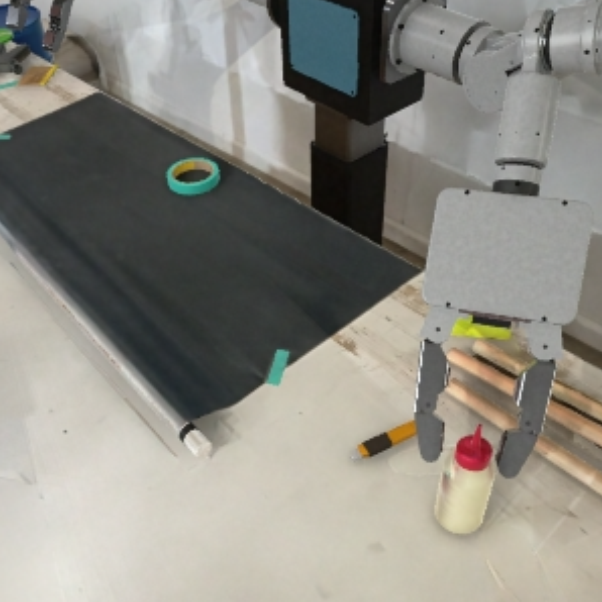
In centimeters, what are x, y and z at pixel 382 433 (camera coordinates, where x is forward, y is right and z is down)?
(88.4, 9.9, 16.2)

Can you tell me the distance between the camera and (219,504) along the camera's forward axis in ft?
2.705

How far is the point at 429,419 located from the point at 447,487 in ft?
0.240

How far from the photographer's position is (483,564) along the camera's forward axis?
2.514 ft

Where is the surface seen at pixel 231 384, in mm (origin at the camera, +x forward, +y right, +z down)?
(961, -94, 113)

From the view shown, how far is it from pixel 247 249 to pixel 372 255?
0.663 ft

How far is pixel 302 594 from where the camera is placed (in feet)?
2.435

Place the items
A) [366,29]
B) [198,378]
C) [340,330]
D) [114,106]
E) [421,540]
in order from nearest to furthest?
[421,540] < [198,378] < [340,330] < [366,29] < [114,106]

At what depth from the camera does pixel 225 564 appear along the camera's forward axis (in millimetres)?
768

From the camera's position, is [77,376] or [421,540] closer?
[421,540]

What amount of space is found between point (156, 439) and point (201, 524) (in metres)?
0.139

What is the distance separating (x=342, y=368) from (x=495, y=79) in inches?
23.91

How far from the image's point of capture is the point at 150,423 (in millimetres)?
915

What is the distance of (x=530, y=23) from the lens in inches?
30.19

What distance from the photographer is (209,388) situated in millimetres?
950

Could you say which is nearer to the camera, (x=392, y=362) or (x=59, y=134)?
(x=392, y=362)

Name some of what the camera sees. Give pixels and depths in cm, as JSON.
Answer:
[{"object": "black mat", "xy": [198, 306], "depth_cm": 108.0}, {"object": "glue bottle", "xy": [455, 516], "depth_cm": 76.9}]

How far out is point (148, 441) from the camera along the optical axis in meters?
0.893
